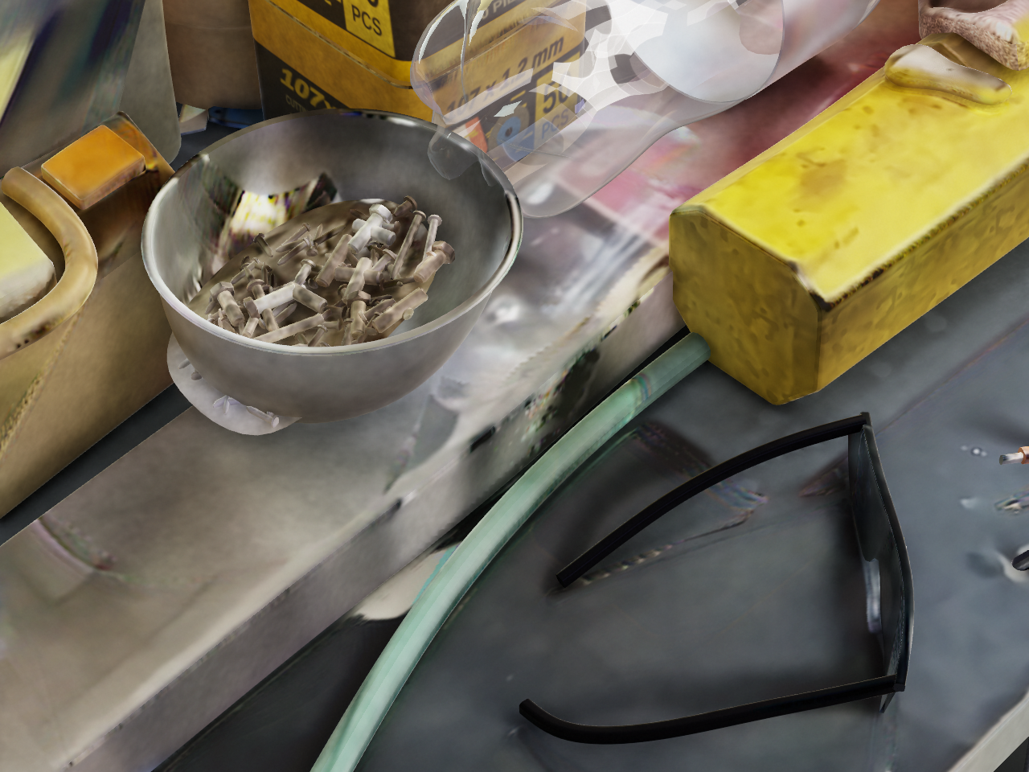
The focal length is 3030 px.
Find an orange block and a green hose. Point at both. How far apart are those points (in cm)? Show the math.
Orange block: pixel (73, 173), depth ≈ 135.7 cm
Green hose: pixel (616, 415), depth ≈ 136.5 cm
Difference in the image plane ≈ 26.7 cm
Depth difference = 136.5 − 135.7 = 0.8 cm
Straight-line distance = √(difference in the image plane² + depth difference²) = √(26.7² + 0.8²) = 26.7 cm
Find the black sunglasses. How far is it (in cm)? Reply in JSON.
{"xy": [865, 491], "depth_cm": 132.3}
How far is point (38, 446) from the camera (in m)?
1.336
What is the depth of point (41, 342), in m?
1.304
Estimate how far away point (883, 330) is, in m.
1.367
